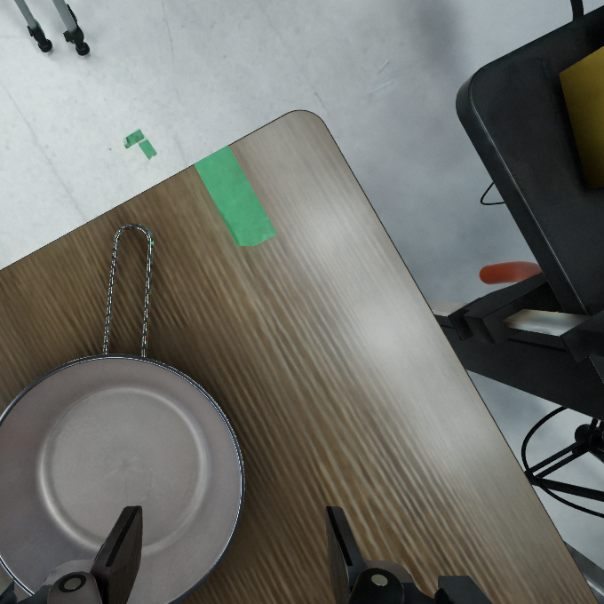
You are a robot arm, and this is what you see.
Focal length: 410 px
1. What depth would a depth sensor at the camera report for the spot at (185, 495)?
About 0.239 m
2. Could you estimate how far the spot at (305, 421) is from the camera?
About 0.249 m
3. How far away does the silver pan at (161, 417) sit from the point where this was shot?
About 0.234 m
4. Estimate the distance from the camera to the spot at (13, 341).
About 0.219 m
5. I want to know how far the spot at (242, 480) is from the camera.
About 0.220 m
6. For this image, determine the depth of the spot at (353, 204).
About 0.247 m
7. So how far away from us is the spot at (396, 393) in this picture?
About 0.257 m
